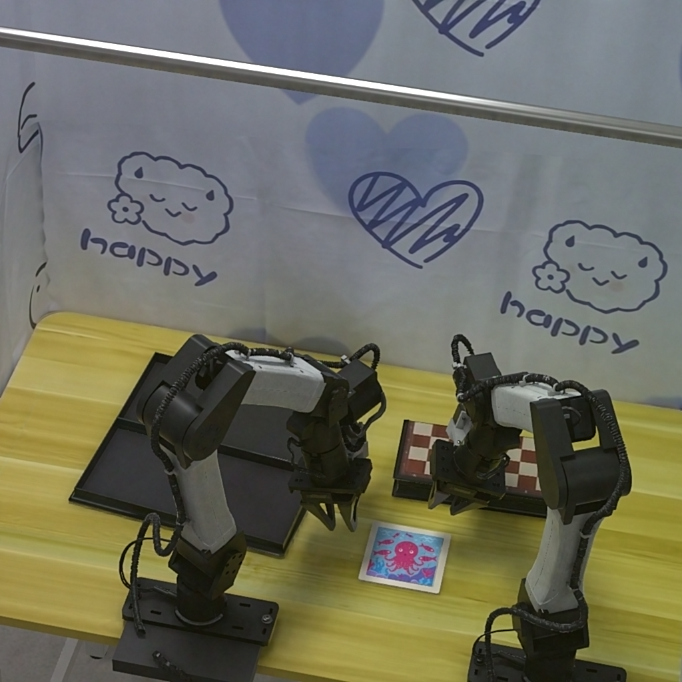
<question>Okay, point <662, 126> versus point <231, 641>: which one's closer to the camera?</question>
<answer>It looks like point <662, 126> is nearer.</answer>
<question>Is point <234, 653> located more distant from the camera compared to point <66, 659>? Answer yes or no.</question>
<answer>No.</answer>
<question>What's the spatial distance between the puzzle tray near <406, 585> and point <297, 401>? Report lengths in cm. Round it.</question>
<answer>approx 36 centimeters</answer>
